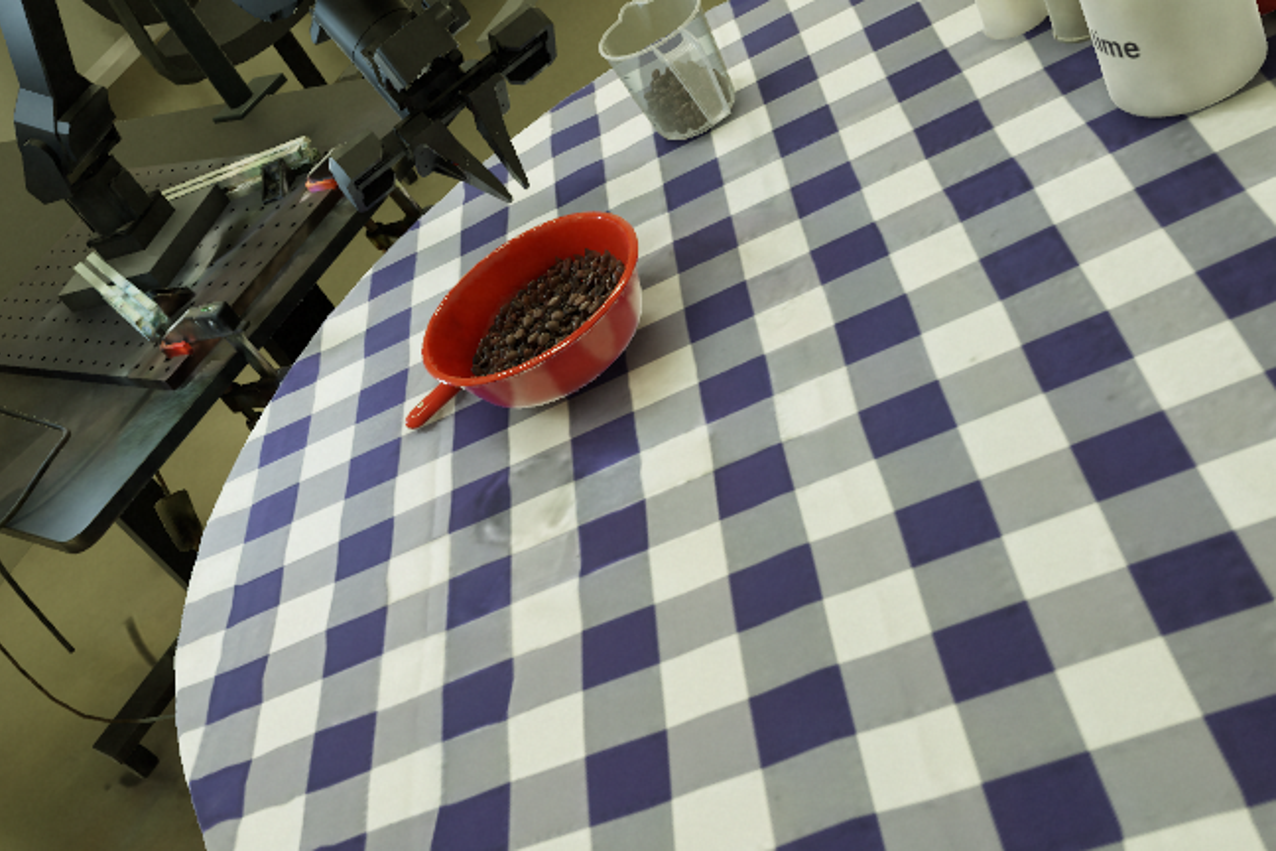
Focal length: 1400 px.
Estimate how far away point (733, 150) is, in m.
1.012
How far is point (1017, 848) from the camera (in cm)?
53.3
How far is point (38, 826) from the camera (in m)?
2.173
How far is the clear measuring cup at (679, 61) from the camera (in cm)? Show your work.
Real span: about 7.5 cm
Edge pixels: (622, 84), (718, 46)
Span in pixels = sqrt((718 - 622)^2 + (84 - 46)^2) = 103 px
Distance = focal length * real span / span in pixels = 1400 * 7.5 / 103 = 101.9 cm
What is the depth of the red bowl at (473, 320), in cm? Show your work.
Real span: about 14.6 cm
Edge pixels: (443, 382), (637, 252)
Span in pixels = sqrt((637 - 443)^2 + (382 - 252)^2) = 234 px
Distance = focal length * real span / span in pixels = 1400 * 14.6 / 234 = 87.4 cm
